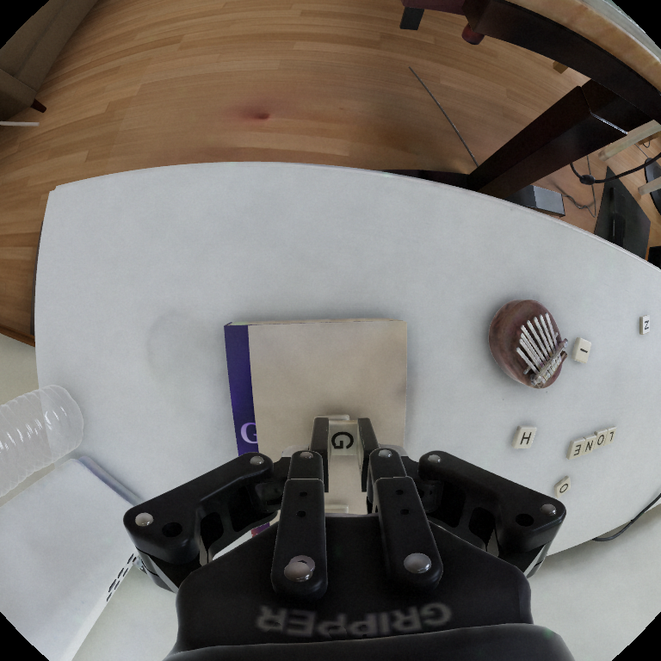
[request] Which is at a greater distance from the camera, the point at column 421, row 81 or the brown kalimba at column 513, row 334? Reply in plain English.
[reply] The point at column 421, row 81 is further away.
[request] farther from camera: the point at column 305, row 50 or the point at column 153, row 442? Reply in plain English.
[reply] It's the point at column 305, row 50.
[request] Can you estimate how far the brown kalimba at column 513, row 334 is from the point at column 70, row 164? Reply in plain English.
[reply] It comes to 1472 mm.
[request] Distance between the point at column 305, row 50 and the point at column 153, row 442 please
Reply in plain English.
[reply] 1191 mm or so.
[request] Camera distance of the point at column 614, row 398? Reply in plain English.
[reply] About 201 mm from the camera.
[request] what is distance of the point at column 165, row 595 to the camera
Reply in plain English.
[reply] It's 191 mm away.
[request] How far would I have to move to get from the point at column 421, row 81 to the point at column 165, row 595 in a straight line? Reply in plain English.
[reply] Somewhere around 1325 mm.
